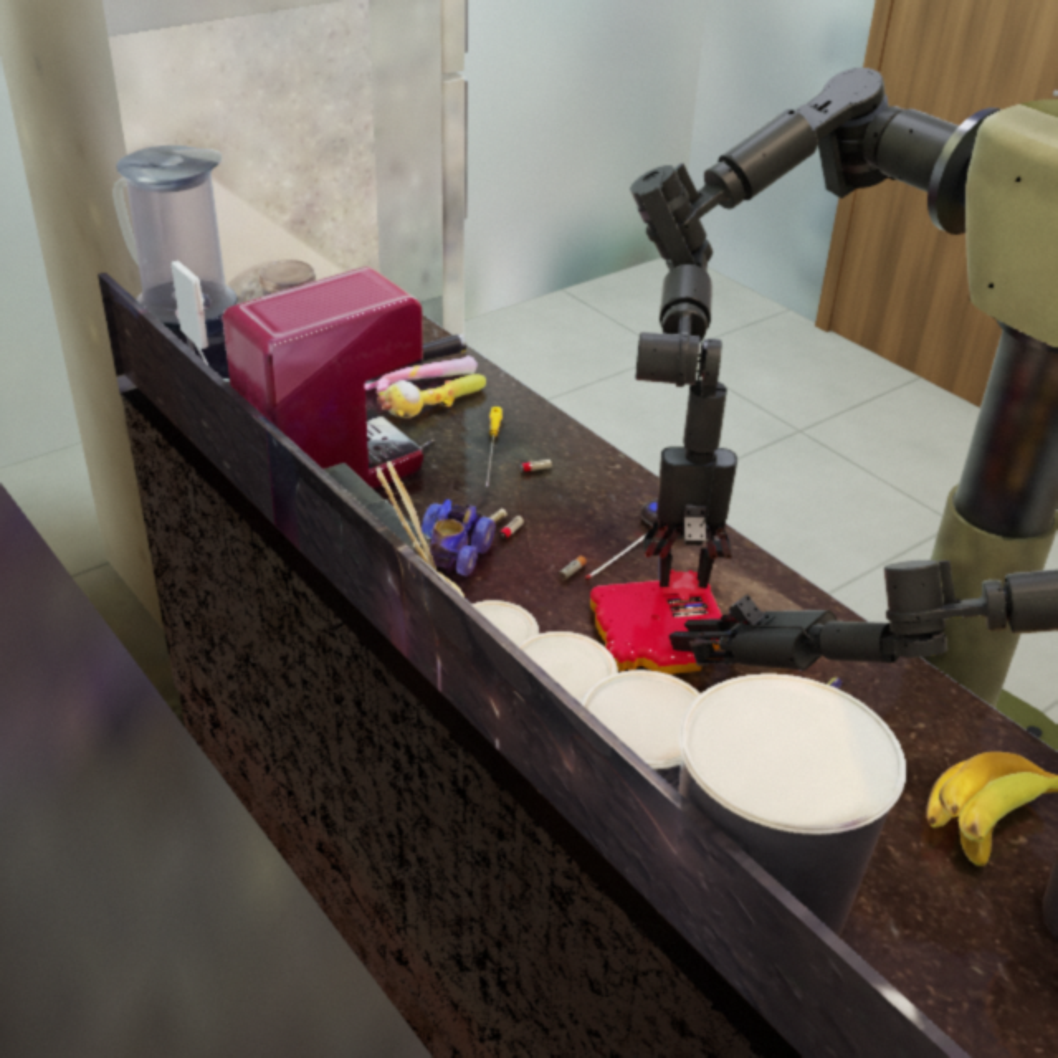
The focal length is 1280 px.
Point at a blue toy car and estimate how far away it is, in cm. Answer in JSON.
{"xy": [460, 523], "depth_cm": 185.7}
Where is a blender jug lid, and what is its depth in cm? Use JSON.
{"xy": [144, 166], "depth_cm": 198.9}
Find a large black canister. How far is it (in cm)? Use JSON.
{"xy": [835, 771], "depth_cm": 124.7}
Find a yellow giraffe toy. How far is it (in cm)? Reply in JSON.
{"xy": [405, 394], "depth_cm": 214.8}
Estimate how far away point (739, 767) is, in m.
1.247
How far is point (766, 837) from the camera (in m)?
1.207
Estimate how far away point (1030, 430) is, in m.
1.691
